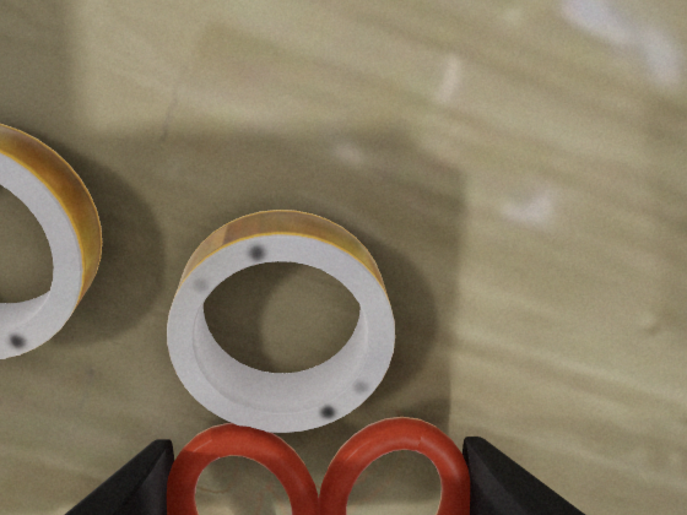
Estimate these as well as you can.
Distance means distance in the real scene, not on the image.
distance from point (79, 185) to point (215, 364) is roughly 3.6 cm
Point (63, 240) appears at a camera distance of 9.0 cm.
In camera coordinates, point (198, 444) has a depth of 10.3 cm.
The range from the camera to point (215, 364) is 10.6 cm.
The depth at point (79, 185) is 9.6 cm.
The camera sees point (242, 433) at a depth of 10.3 cm.
Relative to the camera, point (177, 319) sits at a depth of 9.6 cm.
